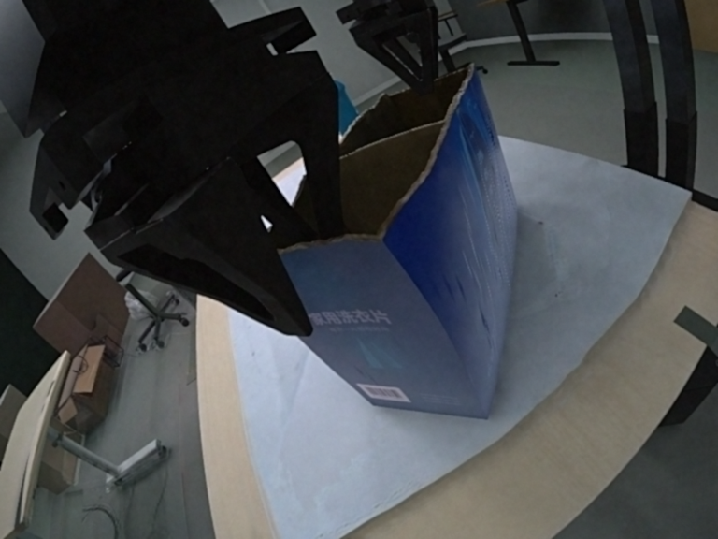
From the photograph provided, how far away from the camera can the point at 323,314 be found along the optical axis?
16.4cm

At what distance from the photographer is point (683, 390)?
14.76 inches

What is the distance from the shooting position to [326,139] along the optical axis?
108 mm

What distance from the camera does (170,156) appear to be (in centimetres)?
6.0

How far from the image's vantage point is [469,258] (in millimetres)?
169

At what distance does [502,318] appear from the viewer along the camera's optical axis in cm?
23.4

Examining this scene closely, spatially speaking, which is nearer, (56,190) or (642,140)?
(56,190)

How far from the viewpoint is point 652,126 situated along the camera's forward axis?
0.438 m

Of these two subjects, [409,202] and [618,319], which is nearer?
[409,202]

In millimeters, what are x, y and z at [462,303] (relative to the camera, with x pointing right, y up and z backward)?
(50, -16, -156)

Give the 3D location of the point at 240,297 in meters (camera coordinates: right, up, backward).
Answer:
(-0.043, -0.010, -0.116)

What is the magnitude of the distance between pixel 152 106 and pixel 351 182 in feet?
0.543

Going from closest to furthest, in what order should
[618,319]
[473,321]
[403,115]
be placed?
[473,321] < [618,319] < [403,115]

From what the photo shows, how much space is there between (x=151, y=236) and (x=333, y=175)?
0.230ft

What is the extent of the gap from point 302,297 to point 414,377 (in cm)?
8.2

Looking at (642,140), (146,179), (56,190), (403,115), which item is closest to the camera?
(56,190)

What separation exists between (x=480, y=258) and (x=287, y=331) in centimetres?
11.9

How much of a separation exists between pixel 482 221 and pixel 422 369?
96 millimetres

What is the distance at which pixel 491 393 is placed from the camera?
8.06 inches

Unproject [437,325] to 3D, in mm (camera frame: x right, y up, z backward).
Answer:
(33, -23, -137)

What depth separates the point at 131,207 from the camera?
0.218ft

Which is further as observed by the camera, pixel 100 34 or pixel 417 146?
pixel 417 146
